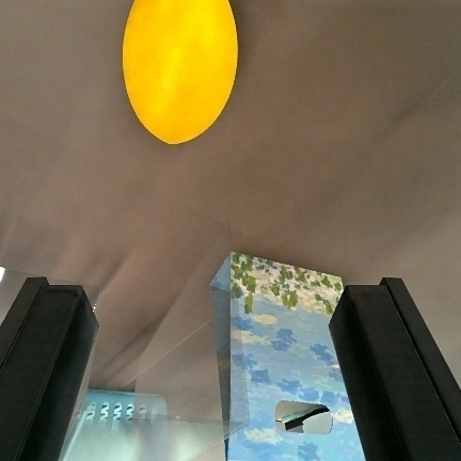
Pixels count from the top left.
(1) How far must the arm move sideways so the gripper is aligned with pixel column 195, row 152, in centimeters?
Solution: left: 1.2 centimeters
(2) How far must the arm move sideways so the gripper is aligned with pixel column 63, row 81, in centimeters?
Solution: left: 8.6 centimeters
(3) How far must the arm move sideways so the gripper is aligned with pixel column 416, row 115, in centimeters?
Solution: right: 12.9 centimeters
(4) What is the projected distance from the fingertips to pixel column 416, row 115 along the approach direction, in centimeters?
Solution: 13.7 centimeters
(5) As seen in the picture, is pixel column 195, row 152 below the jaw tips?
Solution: no
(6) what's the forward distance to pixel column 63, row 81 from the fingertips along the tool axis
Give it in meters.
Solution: 0.129 meters
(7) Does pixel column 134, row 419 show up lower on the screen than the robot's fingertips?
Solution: yes
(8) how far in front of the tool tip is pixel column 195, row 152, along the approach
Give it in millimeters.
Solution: 134 millimeters
